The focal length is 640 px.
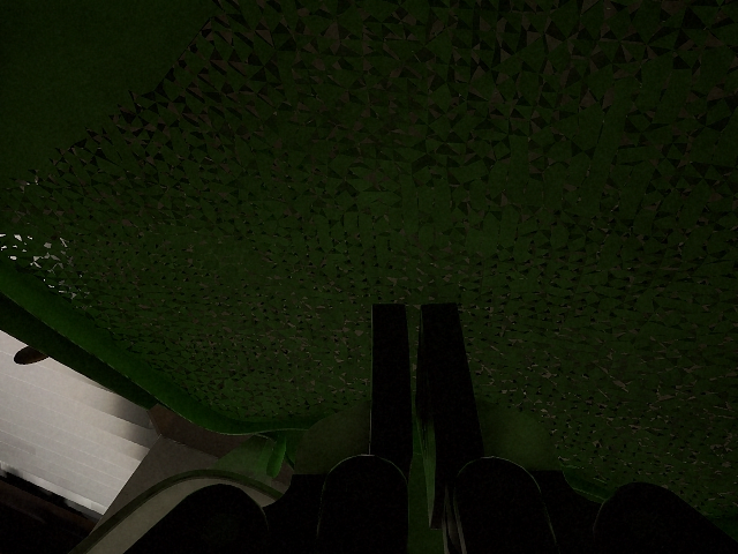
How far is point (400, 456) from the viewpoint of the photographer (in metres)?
0.096

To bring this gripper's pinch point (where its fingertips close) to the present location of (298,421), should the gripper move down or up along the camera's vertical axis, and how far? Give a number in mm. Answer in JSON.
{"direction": "down", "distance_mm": 35}

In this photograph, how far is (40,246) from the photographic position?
6.37 inches

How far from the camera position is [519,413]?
4.16 inches

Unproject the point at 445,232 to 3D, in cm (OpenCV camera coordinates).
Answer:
(1.6, -0.9, 13.1)

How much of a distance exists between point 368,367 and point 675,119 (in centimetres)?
11.0

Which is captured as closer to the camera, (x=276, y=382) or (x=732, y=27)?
(x=732, y=27)

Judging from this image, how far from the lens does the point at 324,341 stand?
17.8 cm

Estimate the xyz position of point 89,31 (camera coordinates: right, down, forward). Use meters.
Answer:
(-0.045, -0.039, 0.103)

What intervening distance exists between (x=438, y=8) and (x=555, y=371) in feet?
0.331

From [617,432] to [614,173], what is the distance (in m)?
0.094

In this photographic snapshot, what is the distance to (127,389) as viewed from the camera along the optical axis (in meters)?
0.212

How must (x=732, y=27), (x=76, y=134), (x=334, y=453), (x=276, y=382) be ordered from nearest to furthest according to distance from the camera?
(x=732, y=27) → (x=334, y=453) → (x=76, y=134) → (x=276, y=382)

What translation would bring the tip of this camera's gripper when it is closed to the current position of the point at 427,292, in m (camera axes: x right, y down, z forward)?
(0.005, -0.009, 0.017)

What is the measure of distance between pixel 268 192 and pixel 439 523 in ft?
0.234

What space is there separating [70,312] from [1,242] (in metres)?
0.031

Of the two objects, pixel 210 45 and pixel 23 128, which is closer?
pixel 210 45

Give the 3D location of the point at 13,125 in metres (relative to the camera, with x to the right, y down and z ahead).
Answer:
(-0.070, -0.030, 0.126)

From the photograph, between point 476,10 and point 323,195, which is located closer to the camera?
point 476,10

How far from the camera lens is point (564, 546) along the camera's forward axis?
8.7 cm

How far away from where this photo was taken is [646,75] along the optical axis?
0.087m

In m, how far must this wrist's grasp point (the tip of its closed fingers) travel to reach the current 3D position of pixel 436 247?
0.020

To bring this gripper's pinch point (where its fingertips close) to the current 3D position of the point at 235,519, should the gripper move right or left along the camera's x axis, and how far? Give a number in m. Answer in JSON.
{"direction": "left", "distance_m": 0.026}

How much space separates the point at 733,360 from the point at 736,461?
0.137 feet

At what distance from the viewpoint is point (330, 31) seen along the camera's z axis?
0.711ft

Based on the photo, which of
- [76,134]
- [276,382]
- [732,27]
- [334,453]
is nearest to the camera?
[732,27]

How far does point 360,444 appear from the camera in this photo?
101 mm
